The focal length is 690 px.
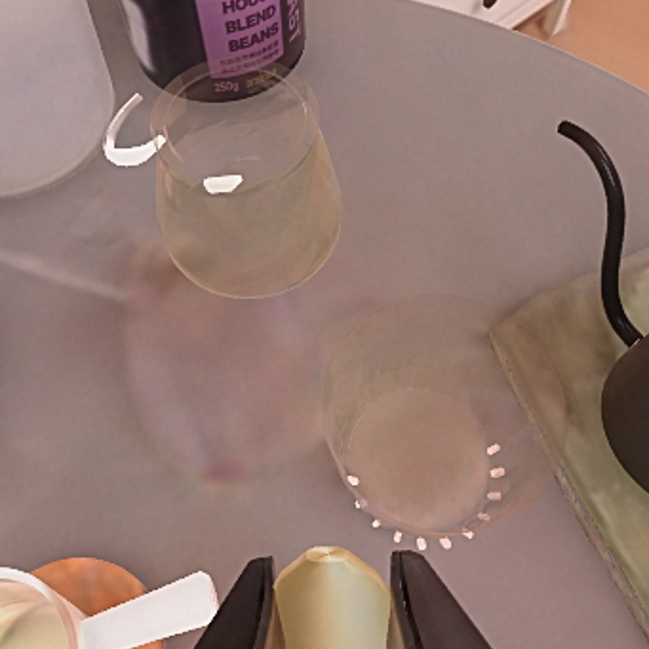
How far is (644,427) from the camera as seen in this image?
0.277 m

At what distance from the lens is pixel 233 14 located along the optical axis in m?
0.339

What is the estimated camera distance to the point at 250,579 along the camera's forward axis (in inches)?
3.58

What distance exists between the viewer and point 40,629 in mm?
275

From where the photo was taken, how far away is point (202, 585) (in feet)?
0.747

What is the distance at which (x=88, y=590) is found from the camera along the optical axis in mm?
285

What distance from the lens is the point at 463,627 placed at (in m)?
0.077
